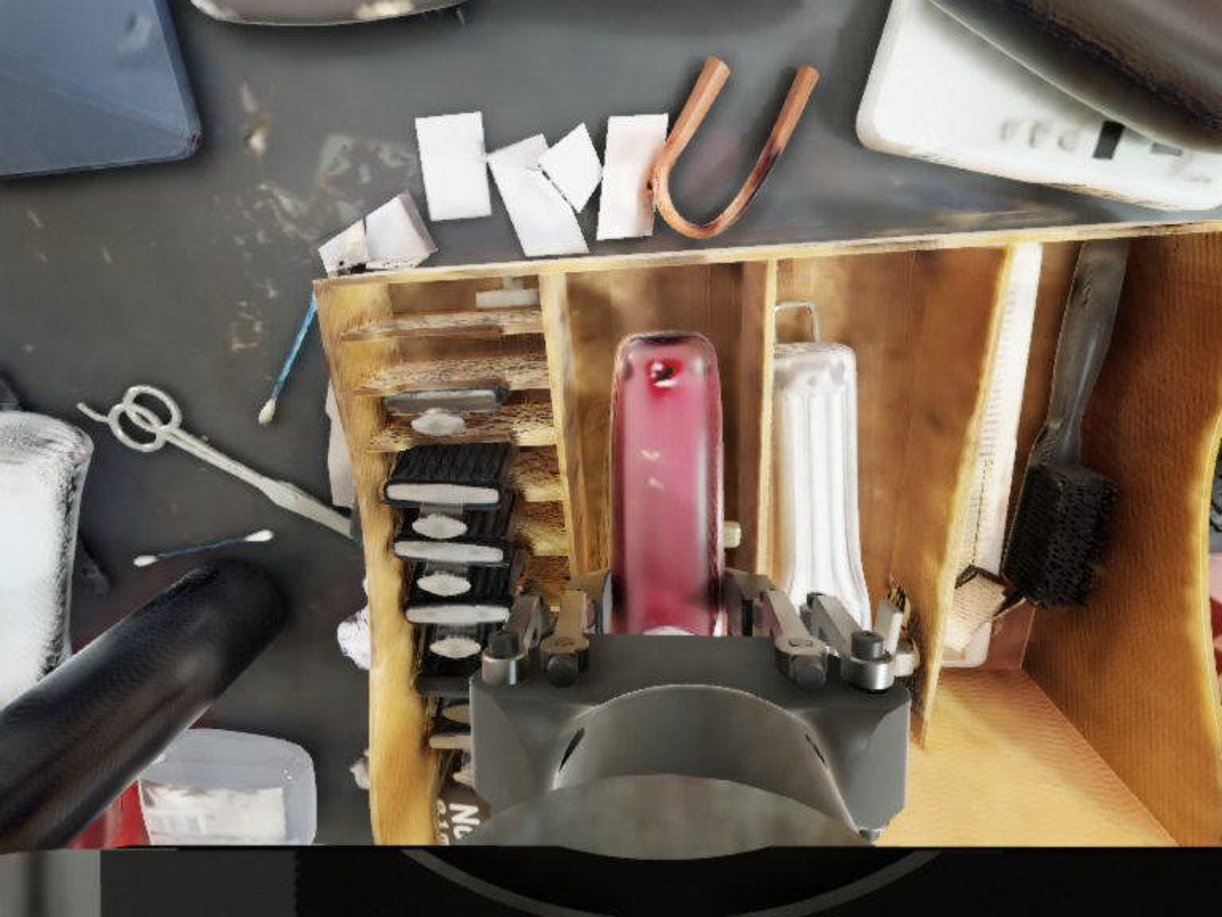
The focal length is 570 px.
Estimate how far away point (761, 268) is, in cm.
20.5
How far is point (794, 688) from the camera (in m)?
0.118
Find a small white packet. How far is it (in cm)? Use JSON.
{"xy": [390, 241], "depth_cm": 24.7}
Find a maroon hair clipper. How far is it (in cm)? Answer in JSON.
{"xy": [651, 374], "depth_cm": 19.2}
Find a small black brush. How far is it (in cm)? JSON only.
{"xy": [1073, 502], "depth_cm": 24.3}
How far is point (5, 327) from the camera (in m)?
0.273
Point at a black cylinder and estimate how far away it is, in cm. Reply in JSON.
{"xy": [193, 655], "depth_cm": 26.3}
